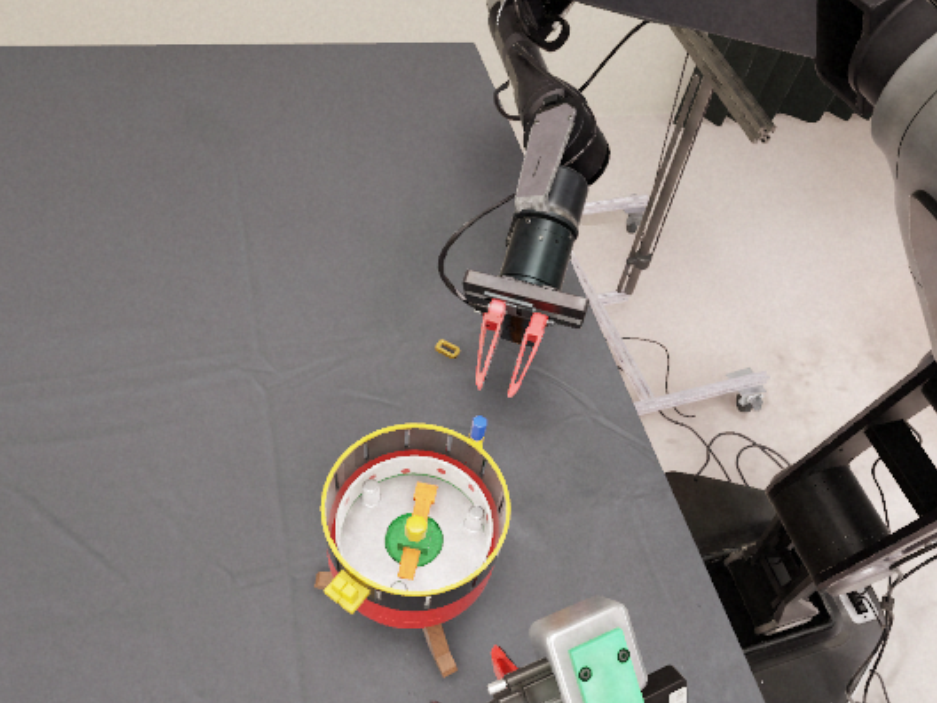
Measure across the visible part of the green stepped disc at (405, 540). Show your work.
Physical size ≈ 4.8 cm
Edges: (385, 540), (441, 540)
Apparent size = 441 − 385 = 56 px
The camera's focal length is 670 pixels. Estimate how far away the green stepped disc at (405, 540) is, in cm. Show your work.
Distance = focal length × physical size ÷ apparent size = 670 × 4.8 ÷ 56 = 57.4 cm
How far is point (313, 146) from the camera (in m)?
1.027
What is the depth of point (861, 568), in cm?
89.5
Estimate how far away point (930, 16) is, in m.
0.462
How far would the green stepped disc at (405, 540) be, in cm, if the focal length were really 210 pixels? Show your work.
Distance = focal length × physical size ÷ apparent size = 210 × 4.8 ÷ 56 = 18.0 cm
